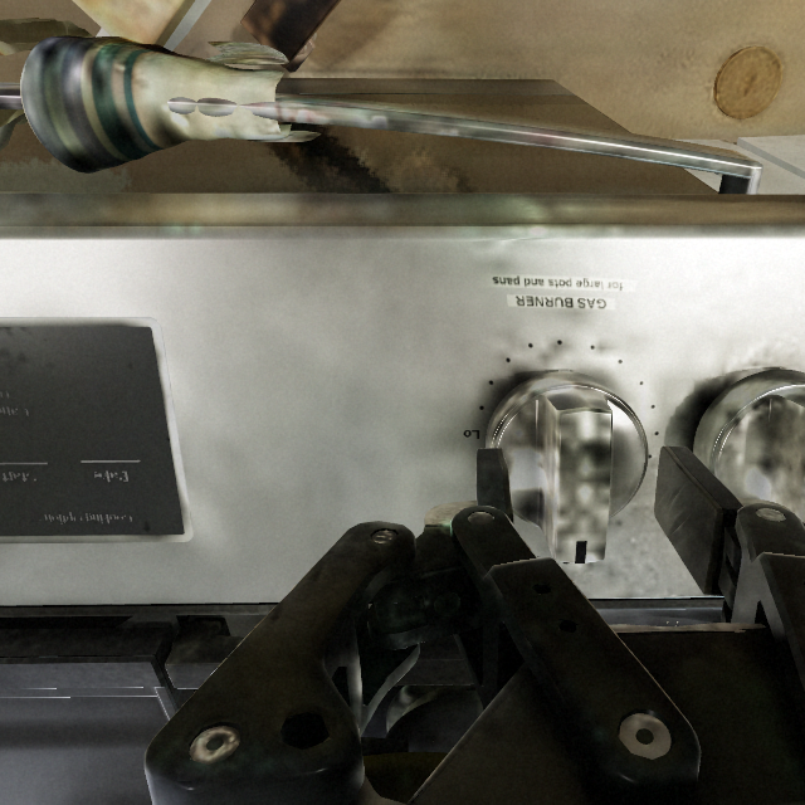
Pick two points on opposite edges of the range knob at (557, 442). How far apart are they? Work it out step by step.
Actual size ≈ 5.2 cm
Edge pixels: (512, 390), (617, 512)
Size in the image = √((617 − 512)² + (512 − 390)²) = 161 px
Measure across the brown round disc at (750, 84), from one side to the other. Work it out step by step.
Actual size ≈ 10.3 cm
Edge pixels: (726, 60), (770, 104)
Size in the image = √((770 − 726)² + (104 − 60)²) = 62 px
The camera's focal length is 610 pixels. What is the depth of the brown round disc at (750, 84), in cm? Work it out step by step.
Distance = focal length × actual size / size in the image = 610 × 10.3 / 62 = 101.3 cm
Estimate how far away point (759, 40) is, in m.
0.934
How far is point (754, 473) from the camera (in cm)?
19.0
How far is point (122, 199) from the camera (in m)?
0.211
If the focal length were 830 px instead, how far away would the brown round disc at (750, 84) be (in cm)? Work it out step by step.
Distance = focal length × actual size / size in the image = 830 × 10.3 / 62 = 137.9 cm
